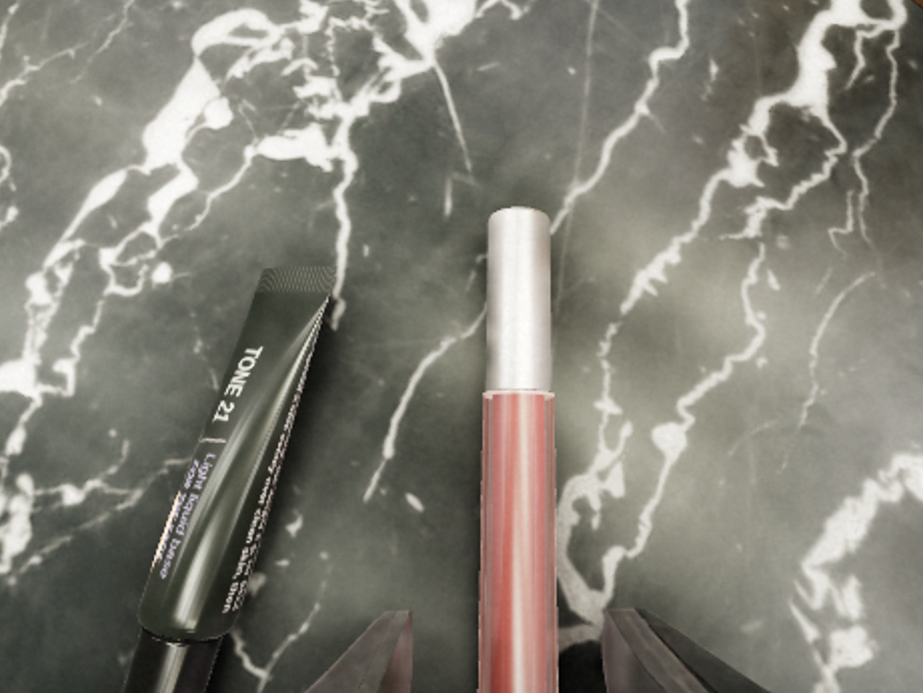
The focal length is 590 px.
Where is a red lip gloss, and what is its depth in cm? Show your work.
Pixel: (523, 441)
Edge pixels: (481, 591), (556, 591)
Size in pixels = 556 − 481 = 75 px
Physical size ≈ 1.4 cm
Depth = focal length × physical size / size in pixels = 590 × 1.4 / 75 = 11.0 cm
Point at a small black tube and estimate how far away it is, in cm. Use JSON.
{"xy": [245, 469], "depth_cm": 11.2}
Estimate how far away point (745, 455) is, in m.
0.129
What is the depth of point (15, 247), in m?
0.141
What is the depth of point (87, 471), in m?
0.128
